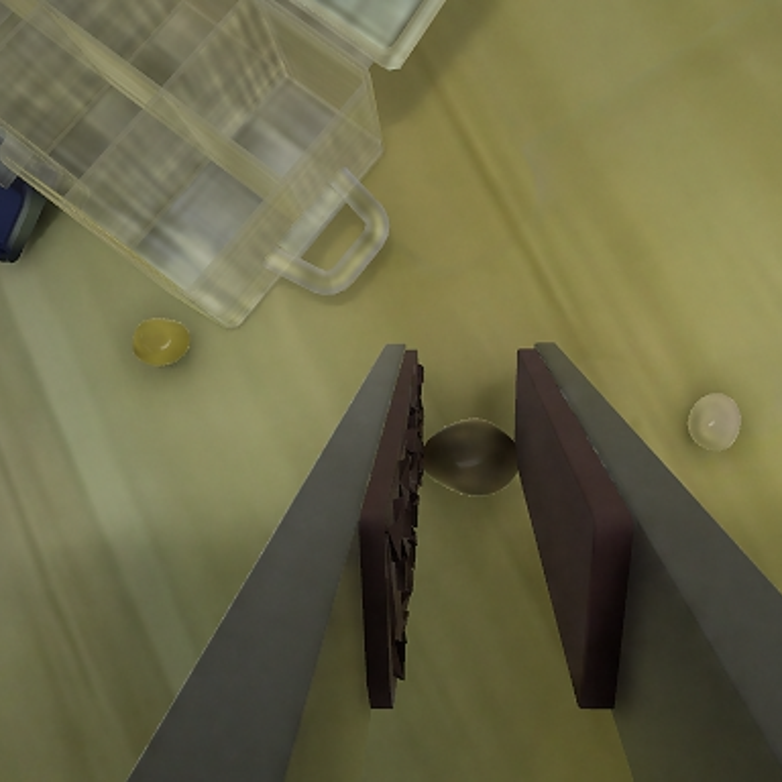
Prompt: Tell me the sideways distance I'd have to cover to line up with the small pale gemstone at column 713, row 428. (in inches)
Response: 2.3 right

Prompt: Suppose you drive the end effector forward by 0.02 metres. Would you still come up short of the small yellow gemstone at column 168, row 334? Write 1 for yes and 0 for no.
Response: 1

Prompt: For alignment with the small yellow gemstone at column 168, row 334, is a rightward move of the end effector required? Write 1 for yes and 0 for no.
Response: 0

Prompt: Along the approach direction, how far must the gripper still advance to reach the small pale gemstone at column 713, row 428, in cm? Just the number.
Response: 3.1

